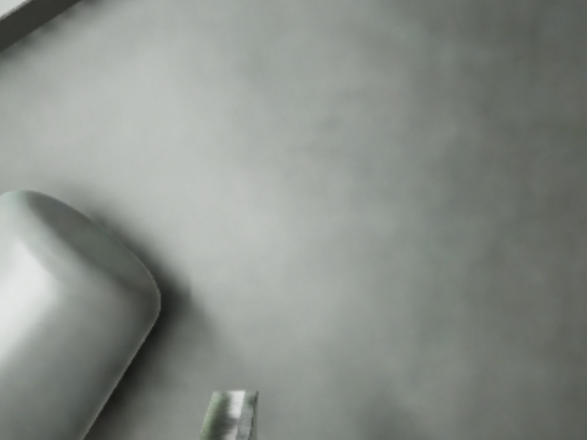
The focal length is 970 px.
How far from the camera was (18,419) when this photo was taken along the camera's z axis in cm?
18.4

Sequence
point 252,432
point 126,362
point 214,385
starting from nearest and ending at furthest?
point 252,432
point 126,362
point 214,385

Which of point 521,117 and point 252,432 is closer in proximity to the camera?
point 252,432

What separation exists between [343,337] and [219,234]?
1.44 inches

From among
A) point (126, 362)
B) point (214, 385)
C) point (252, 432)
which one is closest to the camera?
point (252, 432)

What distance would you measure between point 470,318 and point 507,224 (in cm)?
2.2

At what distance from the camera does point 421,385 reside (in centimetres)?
21.5

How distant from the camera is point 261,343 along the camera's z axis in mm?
220

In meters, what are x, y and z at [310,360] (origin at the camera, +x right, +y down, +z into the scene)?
(0.004, 0.032, 0.218)

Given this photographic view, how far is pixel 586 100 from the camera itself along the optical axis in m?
0.207

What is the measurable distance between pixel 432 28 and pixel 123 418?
113 millimetres

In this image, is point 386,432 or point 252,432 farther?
point 386,432

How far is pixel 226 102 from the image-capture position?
0.720 ft

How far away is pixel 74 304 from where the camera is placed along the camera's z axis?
18.2 centimetres

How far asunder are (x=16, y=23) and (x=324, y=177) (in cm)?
7.5

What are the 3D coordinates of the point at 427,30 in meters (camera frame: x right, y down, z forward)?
(0.029, -0.042, 0.212)

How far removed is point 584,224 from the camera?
20.8cm

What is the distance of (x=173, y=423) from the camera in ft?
0.733

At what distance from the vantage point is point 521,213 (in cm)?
21.0

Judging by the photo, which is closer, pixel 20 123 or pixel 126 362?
pixel 126 362

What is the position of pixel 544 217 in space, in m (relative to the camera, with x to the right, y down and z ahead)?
(0.055, -0.001, 0.209)
